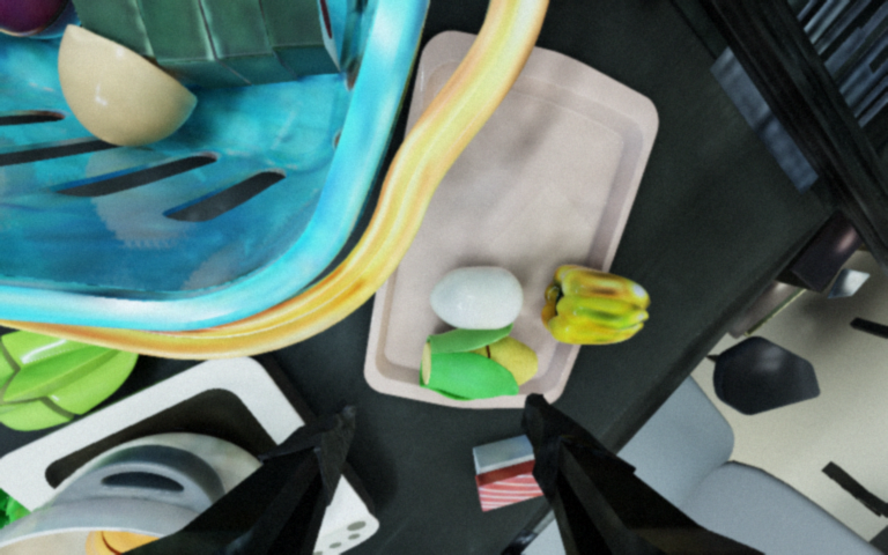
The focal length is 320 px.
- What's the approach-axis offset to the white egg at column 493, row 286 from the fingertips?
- Looks like 0.069 metres.
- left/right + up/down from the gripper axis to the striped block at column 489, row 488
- The gripper should go 0.035 metres to the right and 0.129 metres down.
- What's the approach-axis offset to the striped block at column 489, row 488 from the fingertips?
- Looks like 0.073 metres.
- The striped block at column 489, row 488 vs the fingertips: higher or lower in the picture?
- The striped block at column 489, row 488 is lower in the picture.
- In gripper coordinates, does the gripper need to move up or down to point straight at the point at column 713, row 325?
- To aim directly at the point at column 713, row 325, the end effector must shift, in its own frame, down.
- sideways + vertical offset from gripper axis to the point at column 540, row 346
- The alignment correction needed for the point at column 540, row 346 in the gripper's own frame is 0.074 metres to the right and 0.035 metres down.
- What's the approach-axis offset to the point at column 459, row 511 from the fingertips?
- Looks like 0.104 metres.
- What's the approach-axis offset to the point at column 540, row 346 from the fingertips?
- Looks like 0.111 metres.
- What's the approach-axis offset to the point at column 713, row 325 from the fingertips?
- Looks like 0.139 metres.
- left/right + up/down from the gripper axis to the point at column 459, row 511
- In the gripper's own frame, pointing the fingers straight at the point at column 459, row 511 calls for a shift of 0.016 metres to the right and 0.192 metres down.
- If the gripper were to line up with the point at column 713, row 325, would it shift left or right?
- For the point at column 713, row 325, it's right.
